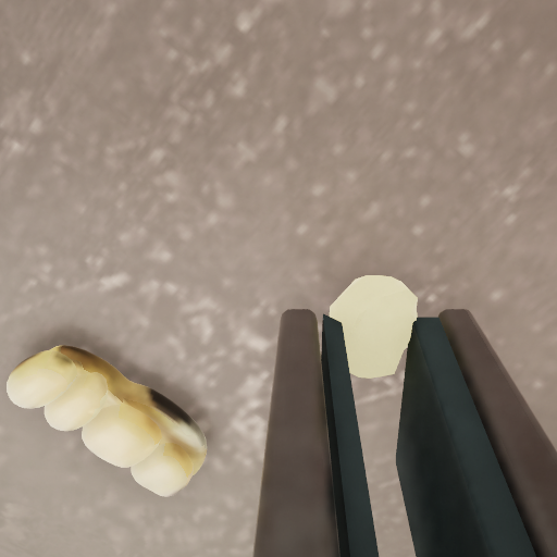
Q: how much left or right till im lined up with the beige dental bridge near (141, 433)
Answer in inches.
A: Just about 1.3 inches to the left.
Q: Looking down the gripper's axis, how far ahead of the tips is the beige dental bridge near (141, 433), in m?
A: Around 0.020 metres to go.
